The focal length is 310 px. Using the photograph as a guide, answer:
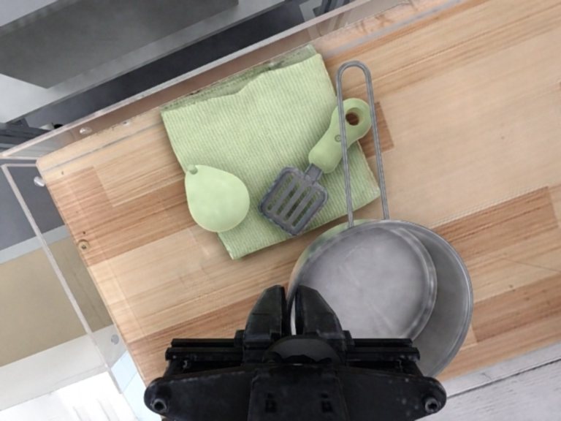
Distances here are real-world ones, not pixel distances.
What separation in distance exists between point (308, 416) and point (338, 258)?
0.103 metres

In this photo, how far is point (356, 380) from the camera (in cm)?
10.5

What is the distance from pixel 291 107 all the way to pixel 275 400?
15.8 centimetres

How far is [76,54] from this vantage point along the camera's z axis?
461 mm

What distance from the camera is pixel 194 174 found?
165 mm

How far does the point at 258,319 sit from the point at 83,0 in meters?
0.431

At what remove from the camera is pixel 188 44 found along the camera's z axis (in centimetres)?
52.2

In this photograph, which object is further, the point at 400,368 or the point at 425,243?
the point at 425,243

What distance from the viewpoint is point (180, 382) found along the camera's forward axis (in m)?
0.105

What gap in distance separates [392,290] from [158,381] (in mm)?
137

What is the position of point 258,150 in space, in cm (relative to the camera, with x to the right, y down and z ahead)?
(-1.4, -3.8, 19.9)

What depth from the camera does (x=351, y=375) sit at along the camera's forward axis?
0.104 m

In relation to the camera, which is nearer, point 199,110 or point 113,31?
point 199,110

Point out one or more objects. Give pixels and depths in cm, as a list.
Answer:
- silver metal pan [375, 295]: 18.8 cm
- light green fruit [204, 184]: 16.6 cm

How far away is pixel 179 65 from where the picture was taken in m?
0.702

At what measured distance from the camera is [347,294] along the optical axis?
0.186 m

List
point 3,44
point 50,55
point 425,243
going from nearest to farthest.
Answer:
point 425,243 → point 3,44 → point 50,55

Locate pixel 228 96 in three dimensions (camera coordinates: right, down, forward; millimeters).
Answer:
(-32, -70, 193)
